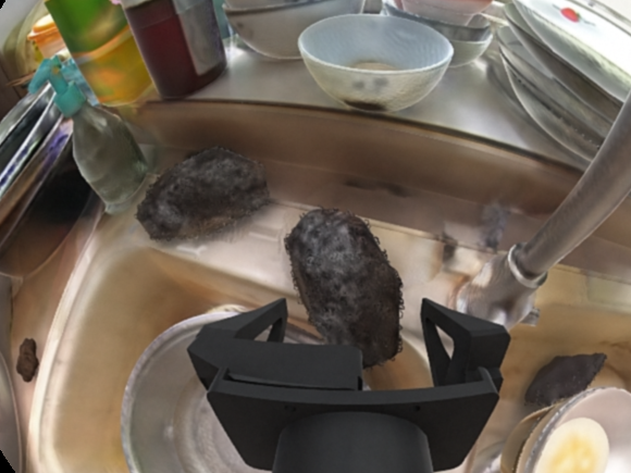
Which object has the greater depth, point 544,86 or the cylindrical plastic container at pixel 165,29?
the cylindrical plastic container at pixel 165,29
Which object has the greater depth, point 153,64 or point 267,445?
point 153,64
Say the depth of the small white bowl at pixel 350,47.
212 mm
So how far away from us is point 573,332 in this picture?
212 mm
Give the depth of point 464,281 relative to the camera.
195 mm
